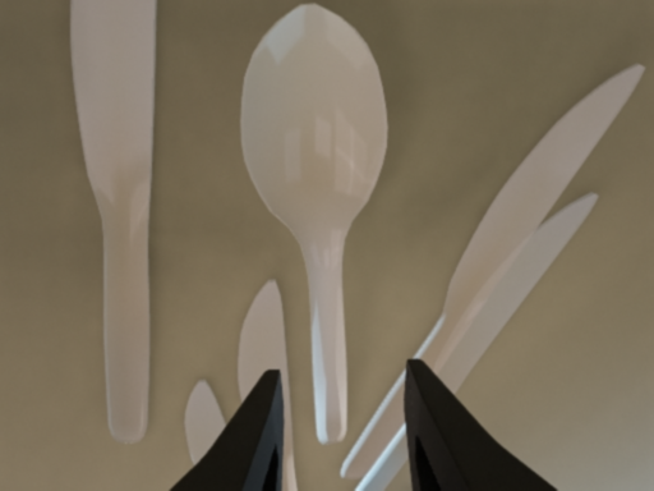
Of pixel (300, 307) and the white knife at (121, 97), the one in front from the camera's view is the white knife at (121, 97).
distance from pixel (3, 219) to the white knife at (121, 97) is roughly 1.7 inches
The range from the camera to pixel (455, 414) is 3.3 inches.
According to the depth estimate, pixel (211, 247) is 5.4 inches from the camera.
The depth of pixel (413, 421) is 4.0 inches.
